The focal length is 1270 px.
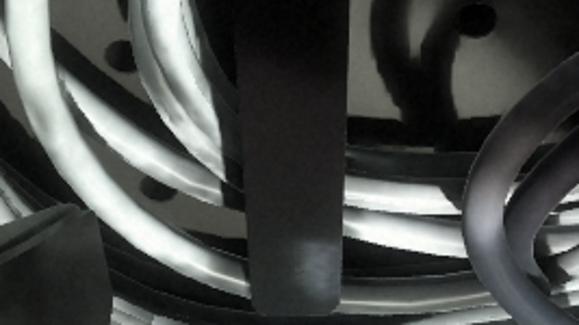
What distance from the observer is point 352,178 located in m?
0.180

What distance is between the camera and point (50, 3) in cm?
17.8

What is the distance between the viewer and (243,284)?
183 mm

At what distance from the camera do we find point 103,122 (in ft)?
0.585

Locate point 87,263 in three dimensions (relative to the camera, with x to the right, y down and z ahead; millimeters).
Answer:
(-15, 7, 94)

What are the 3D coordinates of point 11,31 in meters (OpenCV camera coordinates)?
(-0.033, -0.016, 0.154)

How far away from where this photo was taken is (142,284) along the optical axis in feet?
0.633

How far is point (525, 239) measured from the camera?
6.33 inches

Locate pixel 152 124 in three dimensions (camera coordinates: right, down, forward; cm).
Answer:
(-2.0, -0.6, 19.2)

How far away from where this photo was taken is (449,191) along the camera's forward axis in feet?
0.594

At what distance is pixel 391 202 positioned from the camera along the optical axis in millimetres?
181

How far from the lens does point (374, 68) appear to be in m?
0.185
